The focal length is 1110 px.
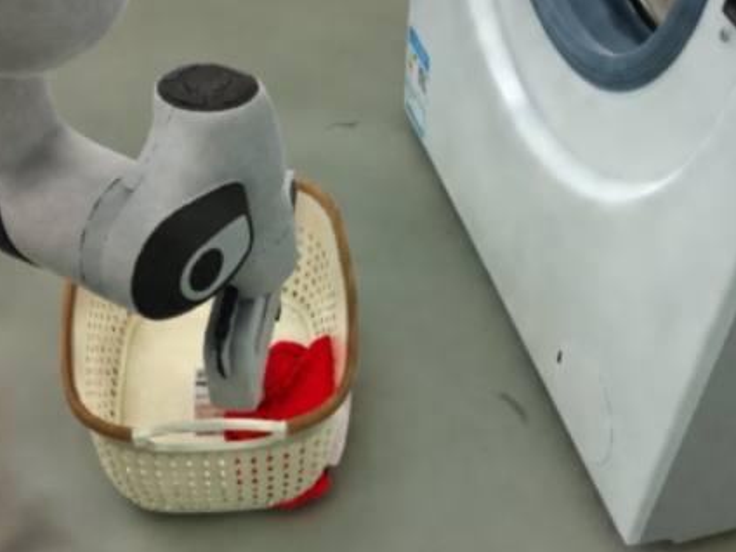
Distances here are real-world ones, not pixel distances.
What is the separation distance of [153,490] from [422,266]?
0.397 meters

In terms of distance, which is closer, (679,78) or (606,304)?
(679,78)

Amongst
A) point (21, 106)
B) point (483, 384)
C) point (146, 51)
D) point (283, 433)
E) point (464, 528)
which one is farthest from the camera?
point (146, 51)

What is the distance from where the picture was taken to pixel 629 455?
0.858 meters

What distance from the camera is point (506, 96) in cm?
97.4

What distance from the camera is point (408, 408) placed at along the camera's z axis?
1.024 meters

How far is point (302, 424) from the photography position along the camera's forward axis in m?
0.820

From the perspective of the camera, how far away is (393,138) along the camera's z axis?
4.241ft

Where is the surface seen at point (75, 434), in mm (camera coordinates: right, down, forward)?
(-263, 143, 988)

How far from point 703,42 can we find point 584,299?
0.255 meters

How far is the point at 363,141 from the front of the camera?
1.286 m

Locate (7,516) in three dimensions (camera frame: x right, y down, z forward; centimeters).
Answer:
(-30.5, 20.3, 92.8)

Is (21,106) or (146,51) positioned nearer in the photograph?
(21,106)

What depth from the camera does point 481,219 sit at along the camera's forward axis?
1094mm

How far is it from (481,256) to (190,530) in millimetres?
402

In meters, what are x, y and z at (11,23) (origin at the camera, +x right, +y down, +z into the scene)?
(-0.174, -0.123, 0.542)

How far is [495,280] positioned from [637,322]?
0.302m

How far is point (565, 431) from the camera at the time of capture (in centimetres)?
101.4

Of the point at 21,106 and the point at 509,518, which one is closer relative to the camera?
the point at 21,106

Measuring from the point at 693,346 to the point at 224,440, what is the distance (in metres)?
0.434

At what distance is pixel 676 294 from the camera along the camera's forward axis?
73.7 cm

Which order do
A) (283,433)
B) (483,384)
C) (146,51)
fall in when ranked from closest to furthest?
(283,433) < (483,384) < (146,51)

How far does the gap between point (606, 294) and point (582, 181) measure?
0.092 meters
